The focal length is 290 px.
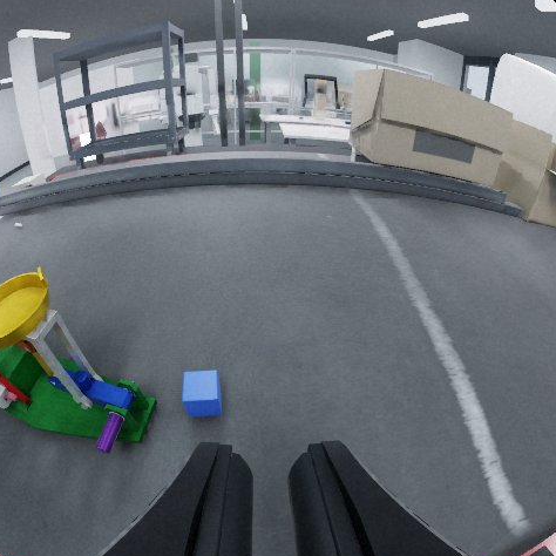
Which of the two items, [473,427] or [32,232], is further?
[32,232]

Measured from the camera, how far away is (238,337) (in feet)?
1.218

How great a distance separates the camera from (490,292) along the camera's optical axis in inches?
18.87

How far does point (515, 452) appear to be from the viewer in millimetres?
232

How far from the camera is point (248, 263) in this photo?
19.81 inches

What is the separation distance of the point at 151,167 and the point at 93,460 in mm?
758

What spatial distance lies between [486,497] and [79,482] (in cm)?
42.9

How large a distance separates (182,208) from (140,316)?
0.373 m

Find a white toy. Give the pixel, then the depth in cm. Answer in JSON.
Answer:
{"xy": [36, 339], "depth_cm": 16.8}

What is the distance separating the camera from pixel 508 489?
0.196m

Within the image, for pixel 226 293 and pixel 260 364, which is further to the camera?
pixel 226 293

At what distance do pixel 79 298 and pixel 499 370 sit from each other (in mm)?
673

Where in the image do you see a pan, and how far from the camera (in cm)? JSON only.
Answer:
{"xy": [4, 323], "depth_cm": 17.0}

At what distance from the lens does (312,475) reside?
6.5 centimetres

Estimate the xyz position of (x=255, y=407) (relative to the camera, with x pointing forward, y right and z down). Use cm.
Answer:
(29.1, -2.3, 13.7)

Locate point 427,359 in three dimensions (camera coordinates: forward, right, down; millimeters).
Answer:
(351, 203, 104)

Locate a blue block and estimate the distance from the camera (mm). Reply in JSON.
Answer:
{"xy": [199, 394], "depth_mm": 259}

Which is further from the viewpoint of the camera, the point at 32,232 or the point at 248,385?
the point at 32,232

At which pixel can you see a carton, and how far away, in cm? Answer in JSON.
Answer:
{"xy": [386, 119], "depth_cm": 70.5}

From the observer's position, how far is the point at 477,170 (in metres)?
0.807

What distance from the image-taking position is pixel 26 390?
24.8 cm
